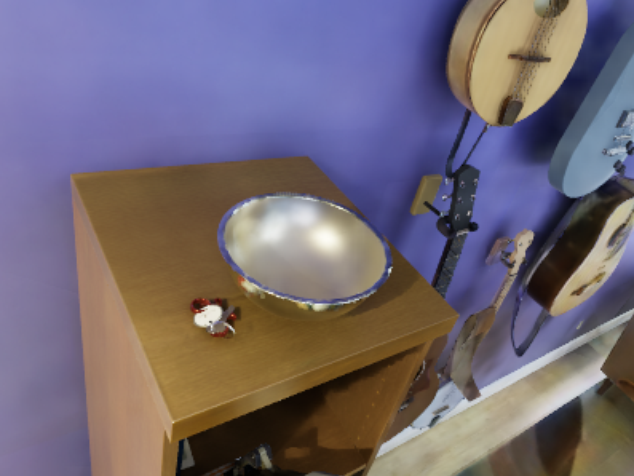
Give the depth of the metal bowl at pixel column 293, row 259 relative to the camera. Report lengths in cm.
66.5
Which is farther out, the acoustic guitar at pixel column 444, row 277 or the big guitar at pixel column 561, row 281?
big guitar
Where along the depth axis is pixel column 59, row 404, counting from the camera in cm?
100.9
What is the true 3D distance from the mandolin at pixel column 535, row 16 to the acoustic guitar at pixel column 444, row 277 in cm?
57.5
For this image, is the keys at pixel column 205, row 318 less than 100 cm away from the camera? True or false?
True.
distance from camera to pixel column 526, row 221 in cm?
154.3
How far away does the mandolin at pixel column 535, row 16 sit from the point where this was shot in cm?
81.9
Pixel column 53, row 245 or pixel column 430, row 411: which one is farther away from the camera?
pixel column 430, row 411
